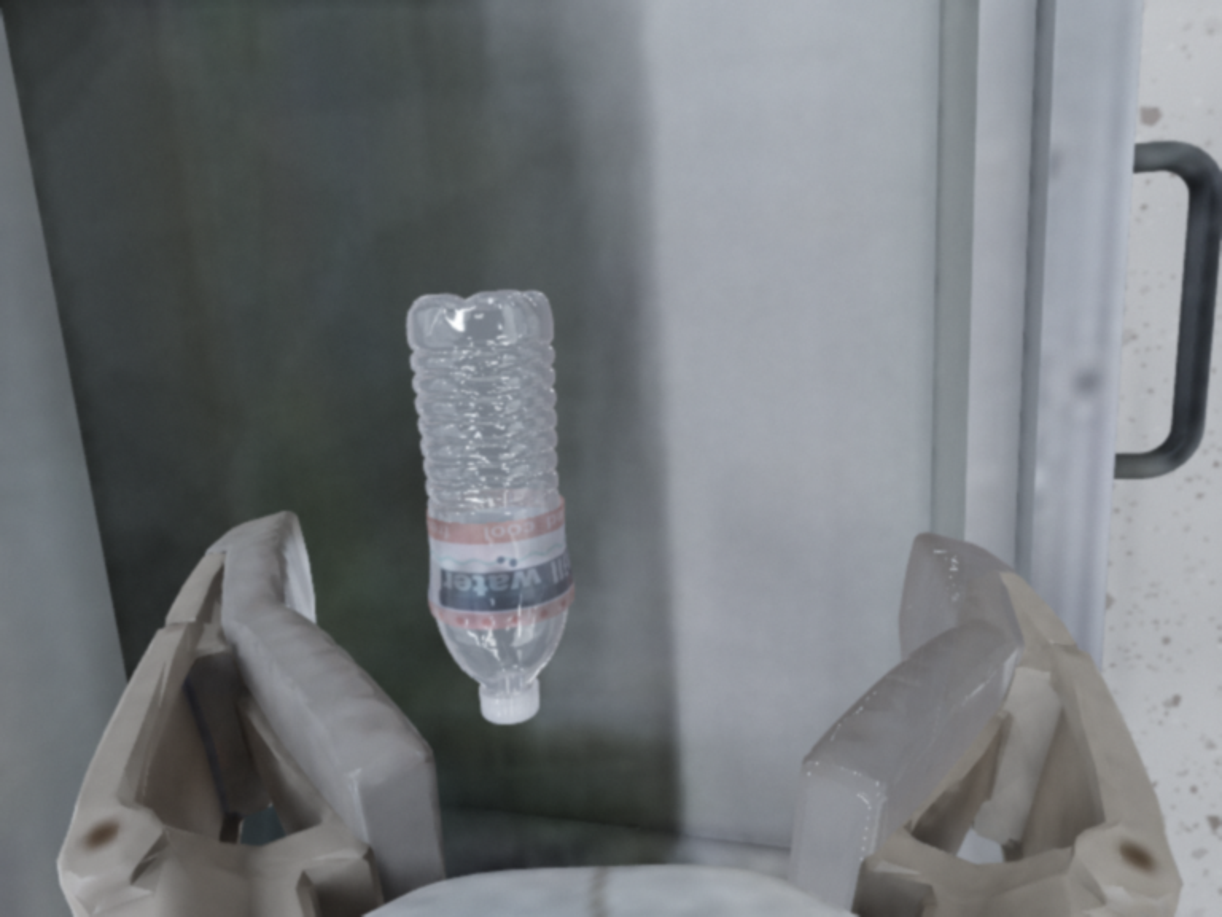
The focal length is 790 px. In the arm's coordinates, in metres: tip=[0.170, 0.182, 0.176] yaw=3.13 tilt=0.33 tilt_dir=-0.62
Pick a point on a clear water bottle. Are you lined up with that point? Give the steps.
Clear water bottle: pixel (486, 451)
Spot straight below the gripper: (734, 417)
Gap right in the image: about -0.095 m
Gap up in the image: about -0.009 m
Image right, in the arm's axes = (cos(yaw), sin(yaw)) = (cos(3.13), sin(3.13)) = (-1.000, 0.012)
Image up, in the arm's axes = (-sin(yaw), cos(yaw)) = (-0.012, -1.000)
Move = gap right * image right + gap up * image up = -0.095 * (-1.000, 0.012) + (-0.009) * (-0.012, -1.000) = (0.095, 0.008) m
Target = tip + move = (0.170, 0.182) + (0.095, 0.008) = (0.265, 0.190) m
Distance to move = sqrt(0.095^2 + 0.008^2) = 0.095 m
Lined up (within 0.02 m)? 0.095 >= 0.02, so no
